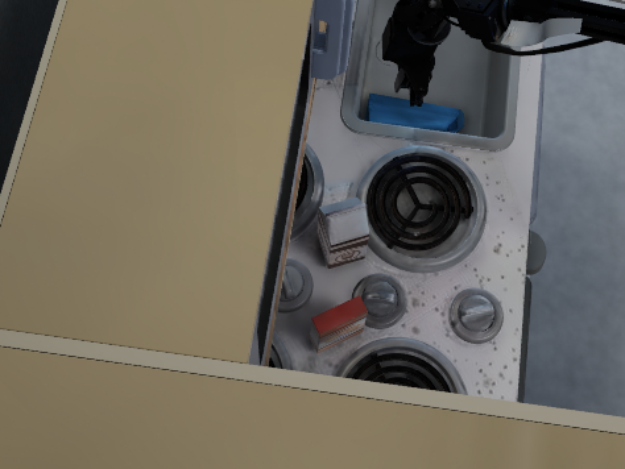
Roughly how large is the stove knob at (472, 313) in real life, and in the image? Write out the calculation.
Real size: about 3.6 cm
Edge pixels: (457, 313), (494, 313)
Size in pixels = 494 - 457 = 37 px
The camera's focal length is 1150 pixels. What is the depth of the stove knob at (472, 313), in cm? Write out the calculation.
Depth = focal length * real size / size in pixels = 1150 * 3.6 / 37 = 111.9 cm
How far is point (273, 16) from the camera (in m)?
0.75
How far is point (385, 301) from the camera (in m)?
1.11
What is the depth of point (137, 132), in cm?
70.2
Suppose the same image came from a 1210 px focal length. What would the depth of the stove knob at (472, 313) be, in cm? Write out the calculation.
Depth = focal length * real size / size in pixels = 1210 * 3.6 / 37 = 117.7 cm
